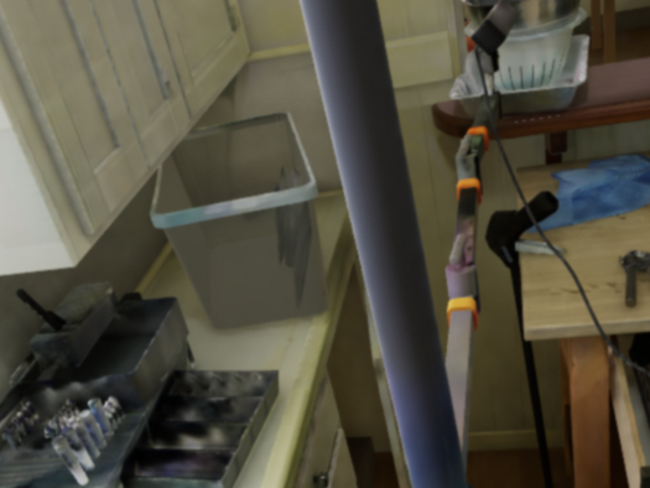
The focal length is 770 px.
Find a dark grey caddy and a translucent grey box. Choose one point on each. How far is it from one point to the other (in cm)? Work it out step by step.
Dark grey caddy: at (223, 416), depth ≈ 119.7 cm
Translucent grey box: at (266, 247), depth ≈ 129.9 cm
Gap across the image ≈ 28.4 cm
Depth gap = 129.9 − 119.7 = 10.2 cm
Distance = √(gap across the image² + depth gap²) = √(28.4² + 10.2²) = 30.2 cm
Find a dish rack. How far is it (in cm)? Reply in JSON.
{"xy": [100, 419], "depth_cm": 103.9}
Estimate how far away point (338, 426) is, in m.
1.52
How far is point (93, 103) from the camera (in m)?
1.04
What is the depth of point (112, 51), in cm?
107.8
